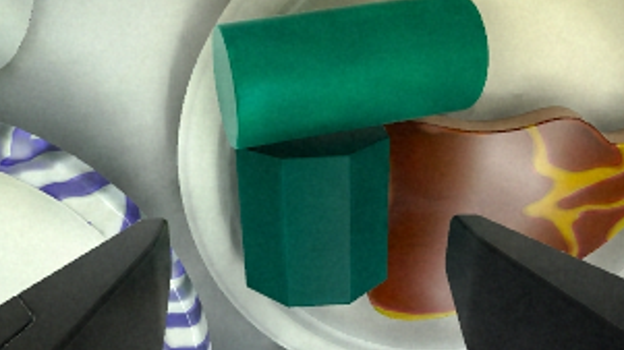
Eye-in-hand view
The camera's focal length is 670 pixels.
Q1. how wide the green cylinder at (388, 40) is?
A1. 3 centimeters

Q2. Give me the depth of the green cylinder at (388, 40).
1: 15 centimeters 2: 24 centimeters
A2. 1

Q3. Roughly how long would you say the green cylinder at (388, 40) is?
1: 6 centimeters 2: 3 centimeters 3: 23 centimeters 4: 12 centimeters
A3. 1

